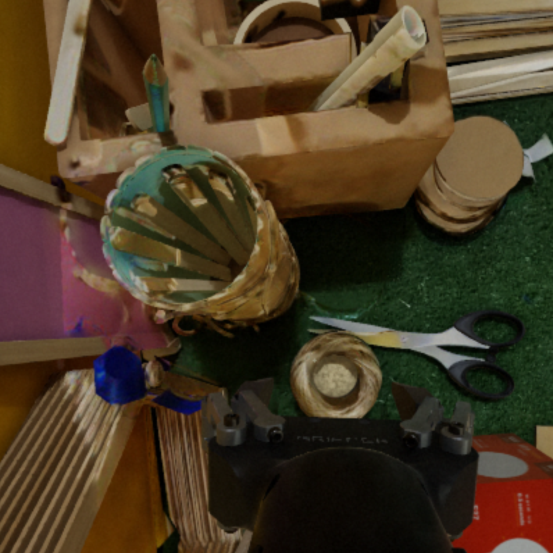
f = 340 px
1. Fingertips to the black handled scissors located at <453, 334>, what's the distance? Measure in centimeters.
Something like 9.9 cm.
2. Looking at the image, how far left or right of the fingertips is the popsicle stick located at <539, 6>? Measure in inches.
Maybe 6.0 in right.
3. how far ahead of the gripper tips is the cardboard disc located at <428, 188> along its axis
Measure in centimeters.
2.3 cm along the approach axis.
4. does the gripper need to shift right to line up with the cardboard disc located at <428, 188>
yes
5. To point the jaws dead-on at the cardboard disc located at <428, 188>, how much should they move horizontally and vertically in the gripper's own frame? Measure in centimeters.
Aligning the claw with the cardboard disc located at <428, 188> in the tool frame takes 6.8 cm right and 13.4 cm up.
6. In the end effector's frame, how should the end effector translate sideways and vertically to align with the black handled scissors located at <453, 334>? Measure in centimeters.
Aligning the claw with the black handled scissors located at <453, 334> in the tool frame takes 9.1 cm right and 2.9 cm up.
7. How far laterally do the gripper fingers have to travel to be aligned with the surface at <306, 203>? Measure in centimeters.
1.8 cm left to line up with the surface at <306, 203>.
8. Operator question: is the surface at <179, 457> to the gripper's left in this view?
yes
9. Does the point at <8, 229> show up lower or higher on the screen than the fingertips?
The point at <8, 229> is higher in the image.
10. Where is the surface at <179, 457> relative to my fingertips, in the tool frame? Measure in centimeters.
In the end effector's frame, the offset from the fingertips to the surface at <179, 457> is 11.4 cm left, 6.3 cm down and 1.3 cm forward.
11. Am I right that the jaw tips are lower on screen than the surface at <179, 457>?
No.
